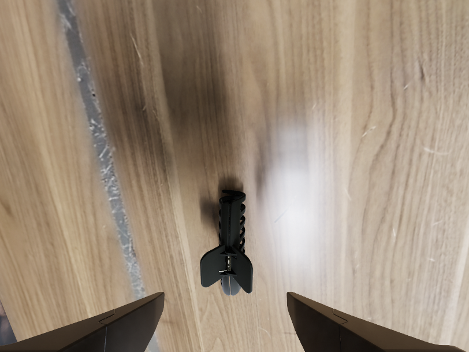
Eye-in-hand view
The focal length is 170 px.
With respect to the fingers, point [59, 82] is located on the left.
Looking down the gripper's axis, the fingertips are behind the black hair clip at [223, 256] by 0.041m.
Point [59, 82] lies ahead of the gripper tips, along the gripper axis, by 0.052m.
